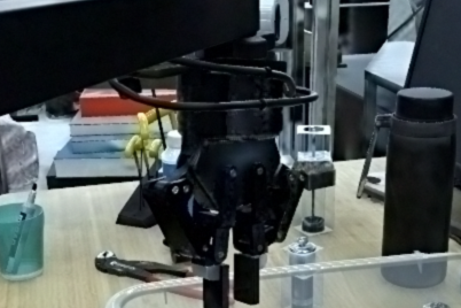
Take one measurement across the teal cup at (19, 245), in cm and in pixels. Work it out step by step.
True size: about 10.5 cm
Endpoints: (11, 203), (26, 279)
Size in the image = sqrt((26 - 11)^2 + (279 - 203)^2) = 77 px
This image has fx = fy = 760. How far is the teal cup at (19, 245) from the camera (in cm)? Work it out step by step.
Distance = focal length * true size / size in the image = 760 * 10.5 / 77 = 103.6 cm
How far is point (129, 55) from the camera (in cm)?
25.5
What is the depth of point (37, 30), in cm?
20.8
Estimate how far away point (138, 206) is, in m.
1.174
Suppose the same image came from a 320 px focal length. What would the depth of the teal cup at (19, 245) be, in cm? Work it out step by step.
Distance = focal length * true size / size in the image = 320 * 10.5 / 77 = 43.6 cm
